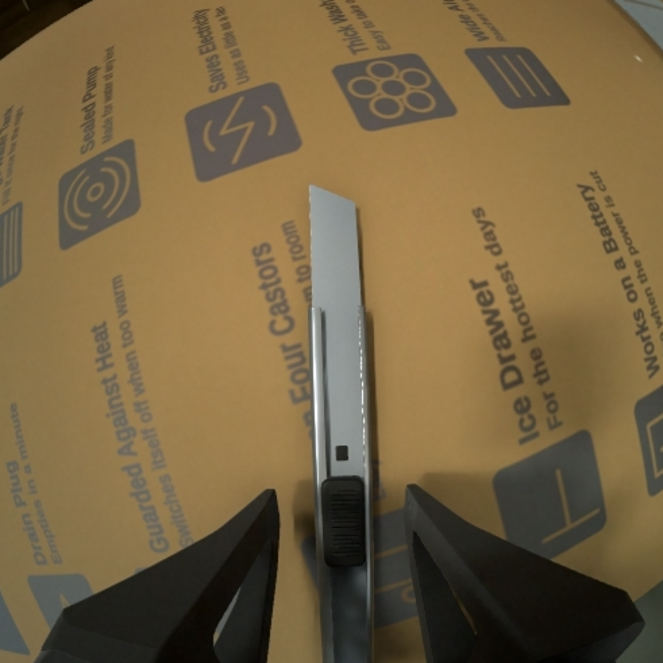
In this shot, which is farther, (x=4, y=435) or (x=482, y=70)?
(x=482, y=70)

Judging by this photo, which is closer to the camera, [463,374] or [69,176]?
[463,374]

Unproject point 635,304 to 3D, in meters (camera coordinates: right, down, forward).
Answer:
(0.128, -0.013, 0.125)

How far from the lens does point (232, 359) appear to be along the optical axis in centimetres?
12.7

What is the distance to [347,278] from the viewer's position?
0.417 feet

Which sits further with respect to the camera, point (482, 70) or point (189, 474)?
point (482, 70)

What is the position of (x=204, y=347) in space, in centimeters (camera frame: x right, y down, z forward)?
(-4.4, 0.5, 12.8)

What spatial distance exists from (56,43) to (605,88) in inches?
14.21

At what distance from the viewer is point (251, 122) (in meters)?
0.144

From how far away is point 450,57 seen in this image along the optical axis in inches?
5.84

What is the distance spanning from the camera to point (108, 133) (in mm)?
148

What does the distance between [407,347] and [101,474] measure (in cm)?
12.4

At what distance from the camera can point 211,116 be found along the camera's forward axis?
0.145 meters

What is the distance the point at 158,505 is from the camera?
0.119m

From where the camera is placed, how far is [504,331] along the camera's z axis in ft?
0.412

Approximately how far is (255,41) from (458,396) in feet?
0.628

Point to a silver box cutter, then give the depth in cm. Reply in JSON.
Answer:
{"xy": [335, 501], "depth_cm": 10.9}

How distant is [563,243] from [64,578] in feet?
0.840
